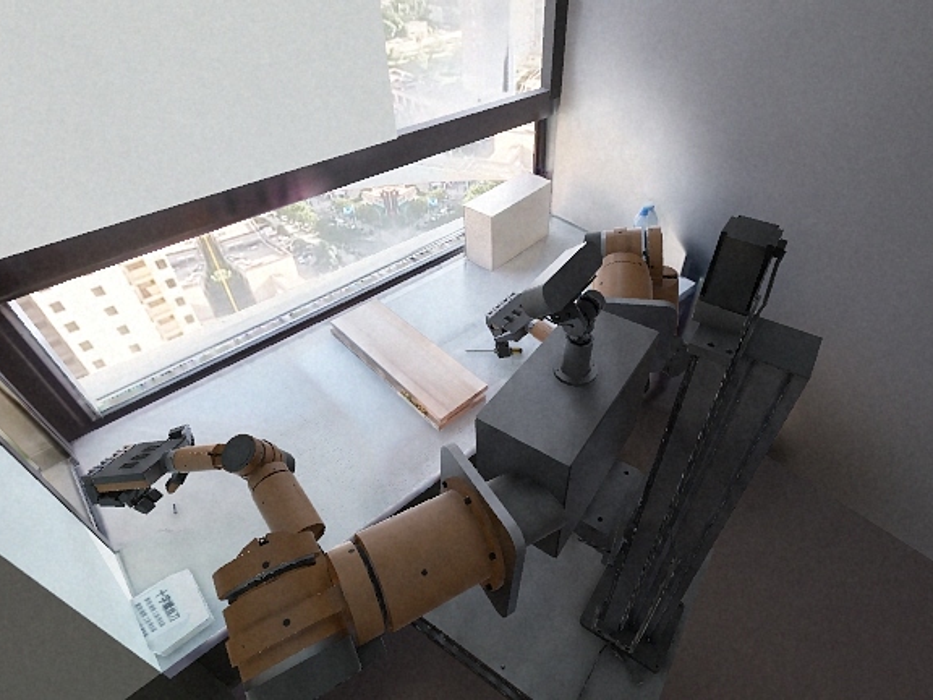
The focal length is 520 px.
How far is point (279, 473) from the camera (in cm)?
100.7
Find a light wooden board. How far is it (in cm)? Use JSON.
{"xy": [394, 355], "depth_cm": 150.9}
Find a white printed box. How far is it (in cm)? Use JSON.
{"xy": [164, 610], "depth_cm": 101.5}
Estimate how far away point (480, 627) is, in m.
1.17
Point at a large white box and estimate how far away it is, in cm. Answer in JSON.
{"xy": [496, 229], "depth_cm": 182.1}
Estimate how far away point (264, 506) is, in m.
0.97
